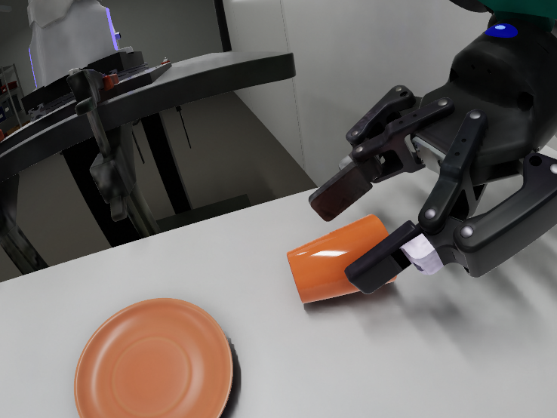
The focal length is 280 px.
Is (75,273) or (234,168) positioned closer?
(75,273)

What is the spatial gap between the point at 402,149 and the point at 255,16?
1914 mm

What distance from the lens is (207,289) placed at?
0.173m

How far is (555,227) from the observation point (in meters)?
0.155

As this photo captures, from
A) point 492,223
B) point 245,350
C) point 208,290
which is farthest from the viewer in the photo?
point 208,290

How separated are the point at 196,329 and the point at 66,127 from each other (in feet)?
0.723

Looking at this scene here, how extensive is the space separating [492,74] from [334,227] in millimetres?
148

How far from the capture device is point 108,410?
101mm

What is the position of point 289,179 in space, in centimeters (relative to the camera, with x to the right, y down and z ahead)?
(6.2, -16.5, 157.5)

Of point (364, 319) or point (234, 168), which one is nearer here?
point (364, 319)

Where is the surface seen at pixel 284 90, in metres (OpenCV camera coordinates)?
(0.033, -0.686, 1.523)

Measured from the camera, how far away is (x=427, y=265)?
0.334 ft

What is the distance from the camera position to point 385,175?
164mm

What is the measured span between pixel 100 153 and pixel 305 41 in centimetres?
104.3

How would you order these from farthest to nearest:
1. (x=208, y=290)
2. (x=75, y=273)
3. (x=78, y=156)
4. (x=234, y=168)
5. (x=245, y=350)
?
(x=234, y=168) → (x=78, y=156) → (x=75, y=273) → (x=208, y=290) → (x=245, y=350)

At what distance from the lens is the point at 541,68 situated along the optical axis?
7.9 cm

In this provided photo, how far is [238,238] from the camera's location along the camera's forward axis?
0.210m

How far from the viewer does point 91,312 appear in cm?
16.2

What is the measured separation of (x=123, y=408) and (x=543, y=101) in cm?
25.8

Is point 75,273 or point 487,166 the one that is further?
point 75,273

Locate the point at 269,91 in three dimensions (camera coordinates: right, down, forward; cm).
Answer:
(-6.2, -83.1, 185.8)

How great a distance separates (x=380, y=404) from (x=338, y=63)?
3.078 feet

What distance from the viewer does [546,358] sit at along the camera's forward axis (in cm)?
8.6
